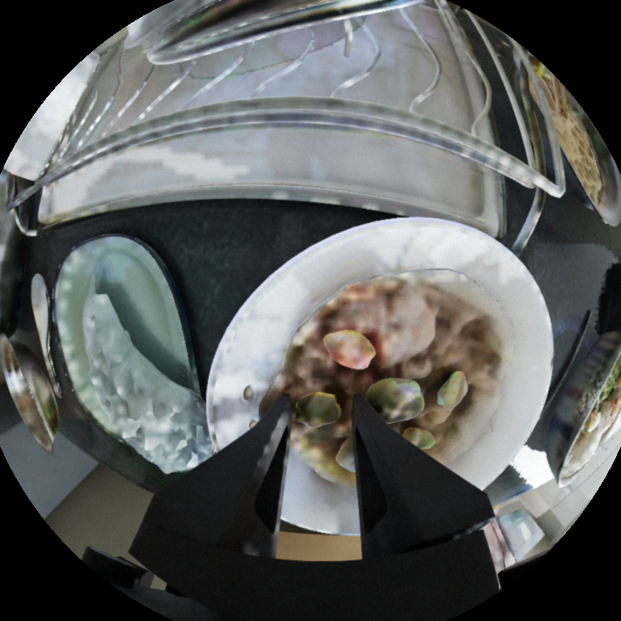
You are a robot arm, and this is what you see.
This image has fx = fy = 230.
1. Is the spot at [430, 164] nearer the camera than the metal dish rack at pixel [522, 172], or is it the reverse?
metal dish rack at pixel [522, 172]
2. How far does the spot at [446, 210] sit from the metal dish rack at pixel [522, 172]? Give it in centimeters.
6.1
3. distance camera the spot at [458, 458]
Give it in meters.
0.097
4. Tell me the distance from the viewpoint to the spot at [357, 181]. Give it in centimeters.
11.1
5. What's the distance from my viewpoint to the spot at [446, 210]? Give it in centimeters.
11.0
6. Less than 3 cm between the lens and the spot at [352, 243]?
No.
